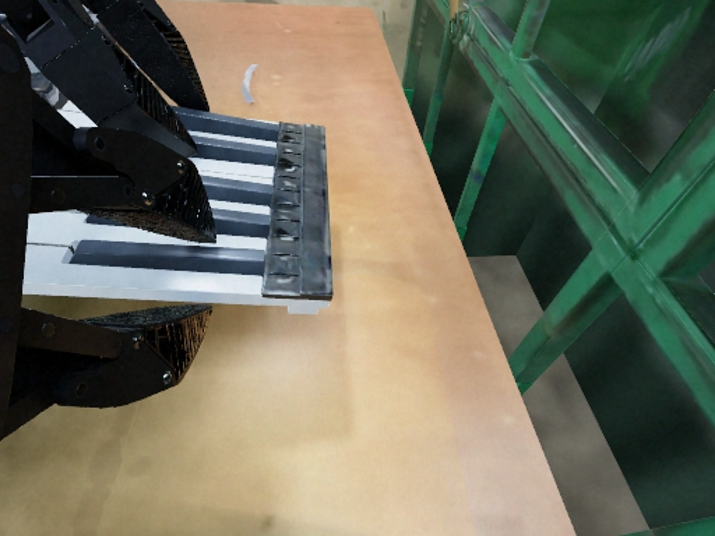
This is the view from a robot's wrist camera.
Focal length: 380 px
[request] left/right distance from the fingertips to the green metal grille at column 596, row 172
Answer in mm.
[reply] right: 245
[request] What's the sideways correction so the jaws line up with point column 700, row 353, in mm?
[reply] right: 261
[request] how much left or right till im lined up with point column 317, row 214
Answer in mm.
[reply] right: 51
